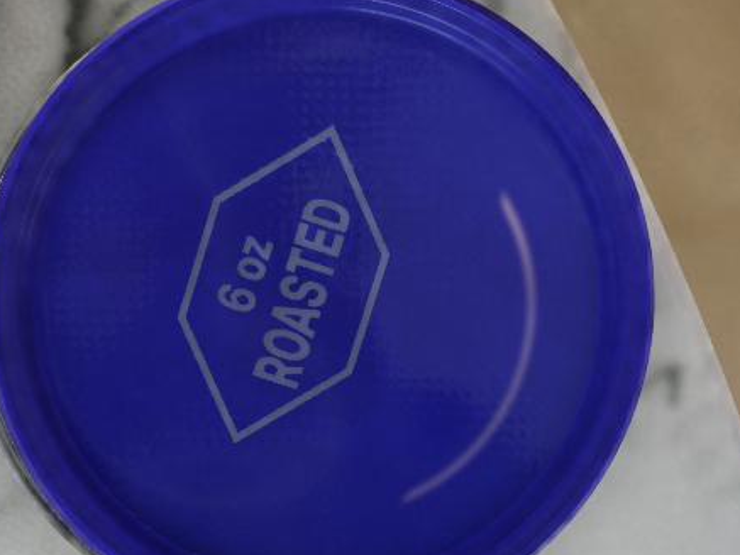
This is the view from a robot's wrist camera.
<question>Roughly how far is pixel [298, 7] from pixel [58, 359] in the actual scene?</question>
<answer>5.4cm</answer>
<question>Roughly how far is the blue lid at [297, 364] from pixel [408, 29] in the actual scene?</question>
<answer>4.5cm</answer>
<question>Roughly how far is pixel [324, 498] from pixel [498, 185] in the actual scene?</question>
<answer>4.7cm</answer>
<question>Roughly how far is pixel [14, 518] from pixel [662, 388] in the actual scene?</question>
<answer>11.5cm</answer>
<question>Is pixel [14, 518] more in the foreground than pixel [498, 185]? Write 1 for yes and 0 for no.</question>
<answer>0</answer>
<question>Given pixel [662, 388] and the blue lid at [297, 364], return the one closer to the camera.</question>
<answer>the blue lid at [297, 364]</answer>
